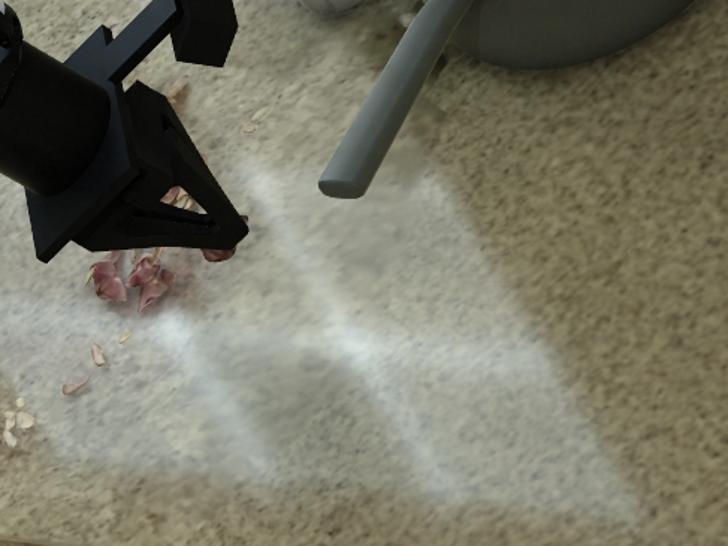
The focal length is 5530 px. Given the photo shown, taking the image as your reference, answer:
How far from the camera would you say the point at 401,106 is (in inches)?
98.66

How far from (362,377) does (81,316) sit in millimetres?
171

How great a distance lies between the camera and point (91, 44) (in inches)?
99.32

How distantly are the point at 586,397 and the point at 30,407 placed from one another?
29.3cm

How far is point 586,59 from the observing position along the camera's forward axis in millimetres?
2602

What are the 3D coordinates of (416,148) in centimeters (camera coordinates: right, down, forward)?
(2.5, -5.9, 261.3)

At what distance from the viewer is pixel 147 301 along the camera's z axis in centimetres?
261.3

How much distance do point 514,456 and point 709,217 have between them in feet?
0.484

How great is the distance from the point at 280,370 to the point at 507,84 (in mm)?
183

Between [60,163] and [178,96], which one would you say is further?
[178,96]

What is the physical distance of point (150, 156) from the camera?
2471 millimetres

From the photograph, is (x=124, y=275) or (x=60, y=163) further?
(x=124, y=275)

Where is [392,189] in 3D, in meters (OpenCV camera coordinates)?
(0.013, -0.039, 2.602)

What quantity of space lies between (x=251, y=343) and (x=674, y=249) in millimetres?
210

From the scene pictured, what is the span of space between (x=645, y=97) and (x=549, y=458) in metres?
0.212

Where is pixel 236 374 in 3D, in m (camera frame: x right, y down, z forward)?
(-0.059, 0.047, 2.562)

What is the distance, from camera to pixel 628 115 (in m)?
2.570

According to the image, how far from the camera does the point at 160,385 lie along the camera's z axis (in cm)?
257.8

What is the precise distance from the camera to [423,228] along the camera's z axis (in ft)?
8.451

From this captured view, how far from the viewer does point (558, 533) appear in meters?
2.416
